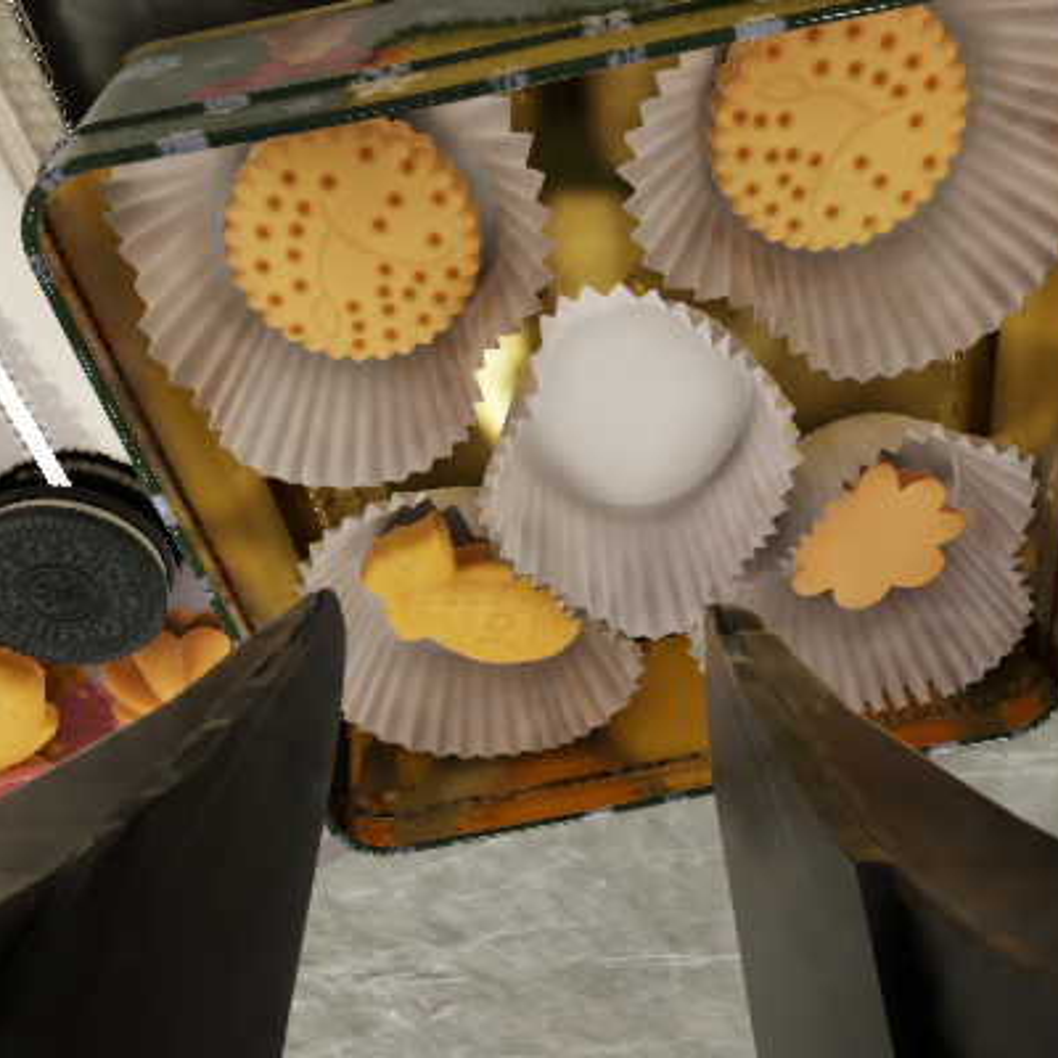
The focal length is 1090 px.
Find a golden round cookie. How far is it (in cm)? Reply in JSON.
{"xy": [358, 215], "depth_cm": 20.1}
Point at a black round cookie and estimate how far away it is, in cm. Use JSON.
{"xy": [54, 564], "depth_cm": 24.4}
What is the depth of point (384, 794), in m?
0.270
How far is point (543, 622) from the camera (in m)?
0.259
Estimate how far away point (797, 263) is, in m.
0.226
